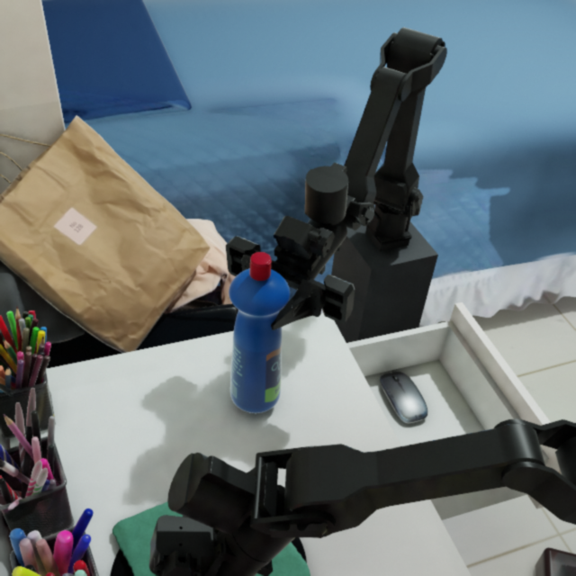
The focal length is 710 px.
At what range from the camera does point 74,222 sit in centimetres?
113.4

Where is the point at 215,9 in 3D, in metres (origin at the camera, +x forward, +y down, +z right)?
(2.172, -0.847, -0.220)

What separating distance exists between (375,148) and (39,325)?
0.57 metres

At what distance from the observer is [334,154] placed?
163.5cm

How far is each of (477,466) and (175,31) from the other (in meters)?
1.75

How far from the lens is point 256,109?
1729 mm

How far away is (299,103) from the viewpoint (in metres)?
1.77

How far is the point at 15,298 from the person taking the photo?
1041 mm

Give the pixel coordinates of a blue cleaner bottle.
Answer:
(248,377)

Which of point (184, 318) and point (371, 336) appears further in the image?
point (371, 336)

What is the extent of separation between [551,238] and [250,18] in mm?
1094

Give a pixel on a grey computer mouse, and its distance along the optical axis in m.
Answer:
(403, 389), 1.236 m

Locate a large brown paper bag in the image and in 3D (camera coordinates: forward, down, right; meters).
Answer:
(76,240), at (1.120, -0.074, -0.332)

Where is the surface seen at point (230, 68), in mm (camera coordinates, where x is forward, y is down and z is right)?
(1879, -577, -150)

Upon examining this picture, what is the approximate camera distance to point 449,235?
189.0 centimetres

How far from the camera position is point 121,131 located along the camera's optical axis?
5.277ft

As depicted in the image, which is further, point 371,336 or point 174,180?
point 174,180

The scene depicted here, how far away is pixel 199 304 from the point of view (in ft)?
4.70

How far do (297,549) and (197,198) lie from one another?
2.915ft
